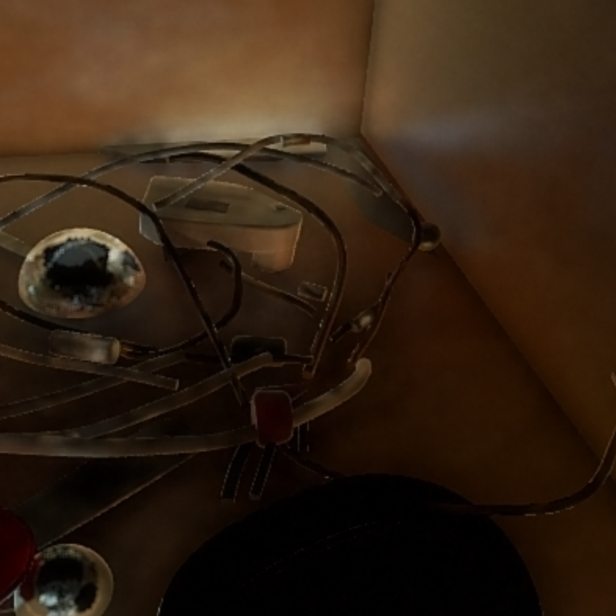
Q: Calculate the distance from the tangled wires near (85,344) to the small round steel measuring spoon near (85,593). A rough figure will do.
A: approx. 6cm
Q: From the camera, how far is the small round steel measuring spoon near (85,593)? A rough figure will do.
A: approx. 11cm
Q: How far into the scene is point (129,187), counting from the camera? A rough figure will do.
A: approx. 27cm
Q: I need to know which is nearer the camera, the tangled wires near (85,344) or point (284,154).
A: the tangled wires near (85,344)
